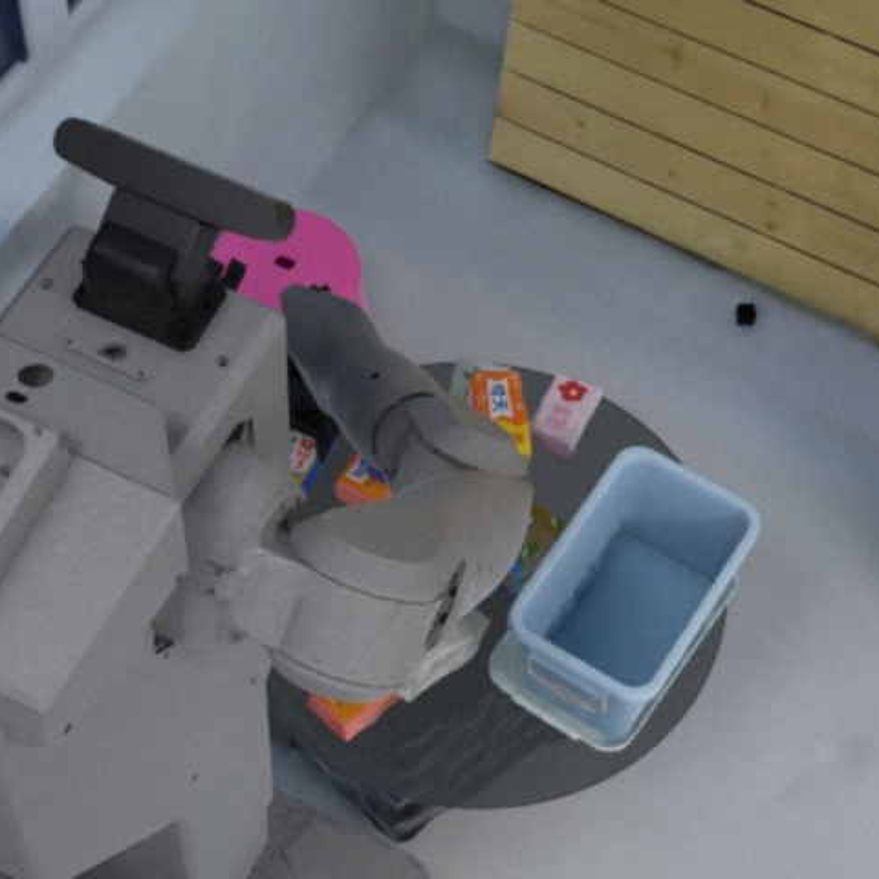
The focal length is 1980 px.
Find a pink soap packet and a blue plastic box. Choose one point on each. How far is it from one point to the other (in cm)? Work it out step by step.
Pink soap packet: pixel (555, 429), depth ≈ 243.2 cm
Blue plastic box: pixel (660, 539), depth ≈ 234.0 cm
Offset across the image ≈ 17.6 cm
Depth offset = 243.2 - 234.0 = 9.2 cm
Total distance = √(offset across the image² + depth offset²) = √(17.6² + 9.2²) = 19.9 cm
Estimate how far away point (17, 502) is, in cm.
120.3
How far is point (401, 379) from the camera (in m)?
1.952
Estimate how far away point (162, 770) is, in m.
1.621
